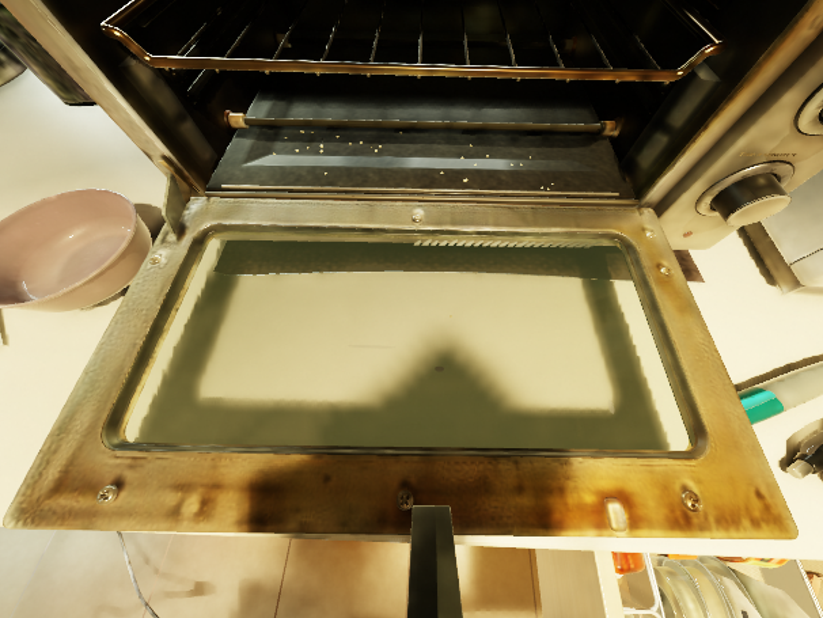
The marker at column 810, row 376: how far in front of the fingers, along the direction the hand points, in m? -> 0.117 metres
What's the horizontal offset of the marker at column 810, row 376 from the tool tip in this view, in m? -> 0.271 metres right
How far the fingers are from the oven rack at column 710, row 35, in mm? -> 259 millimetres
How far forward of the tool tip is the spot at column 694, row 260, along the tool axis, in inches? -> 7.9 inches
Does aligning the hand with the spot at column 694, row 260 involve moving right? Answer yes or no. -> yes
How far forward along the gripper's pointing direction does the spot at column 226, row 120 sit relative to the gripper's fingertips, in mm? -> 172 millimetres
